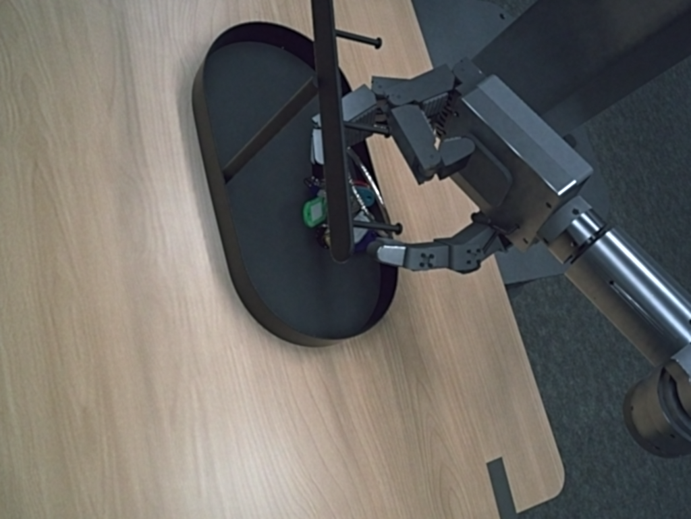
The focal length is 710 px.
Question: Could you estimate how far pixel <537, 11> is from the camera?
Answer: 94.0 cm.

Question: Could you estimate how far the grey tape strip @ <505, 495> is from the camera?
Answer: 64.6 cm.

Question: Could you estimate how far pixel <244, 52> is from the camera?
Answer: 66.3 cm.

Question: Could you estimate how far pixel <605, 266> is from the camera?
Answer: 48.3 cm.

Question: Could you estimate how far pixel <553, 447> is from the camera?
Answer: 69.3 cm.

